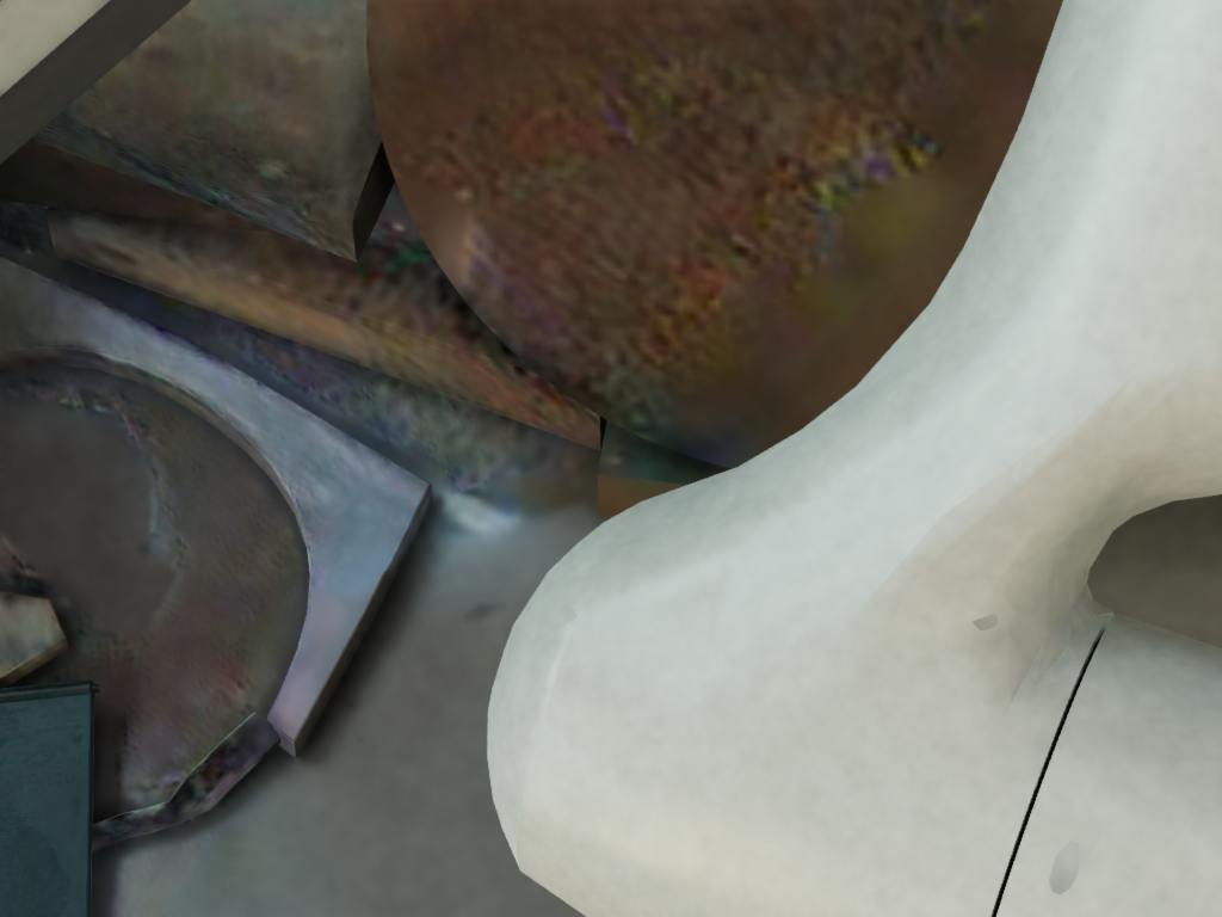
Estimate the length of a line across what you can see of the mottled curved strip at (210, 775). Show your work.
Physical span ≈ 6.3 cm
Opposite edges: (113, 844), (275, 730)
Span in pixels = √((275 − 113)² + (844 − 730)²) = 198 px
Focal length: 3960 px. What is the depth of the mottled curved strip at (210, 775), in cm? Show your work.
Distance from the camera = focal length × physical span ÷ span in pixels = 3960 × 6.3 ÷ 198 = 126.0 cm
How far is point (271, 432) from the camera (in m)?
1.329
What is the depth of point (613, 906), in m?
0.882
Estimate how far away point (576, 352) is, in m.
1.279
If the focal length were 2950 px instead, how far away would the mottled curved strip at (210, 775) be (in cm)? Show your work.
Distance from the camera = focal length × physical span ÷ span in pixels = 2950 × 6.3 ÷ 198 = 93.9 cm
